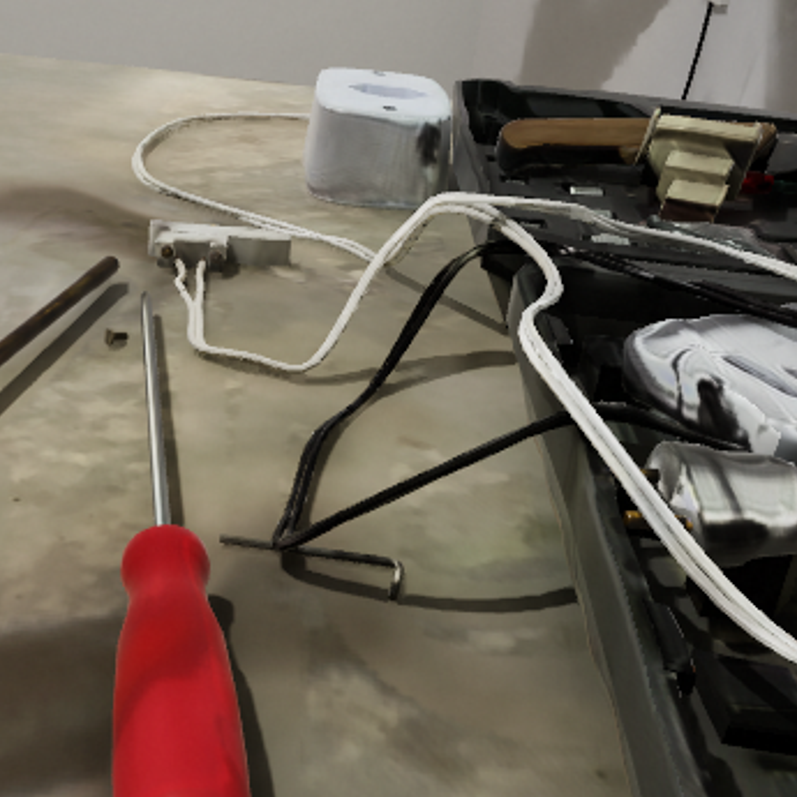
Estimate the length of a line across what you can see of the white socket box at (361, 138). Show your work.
Physical size: about 6.8 cm
Endpoints: (307, 134), (450, 145)
Apparent size = sqrt((450 - 307)^2 + (145 - 134)^2) = 143 px
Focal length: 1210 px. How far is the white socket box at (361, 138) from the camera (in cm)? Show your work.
Depth = focal length * physical size / apparent size = 1210 * 6.8 / 143 = 57.5 cm
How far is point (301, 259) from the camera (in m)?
0.507
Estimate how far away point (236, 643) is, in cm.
28.3
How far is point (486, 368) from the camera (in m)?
0.431
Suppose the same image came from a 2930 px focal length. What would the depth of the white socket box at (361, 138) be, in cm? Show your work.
Depth = focal length * physical size / apparent size = 2930 * 6.8 / 143 = 139.3 cm
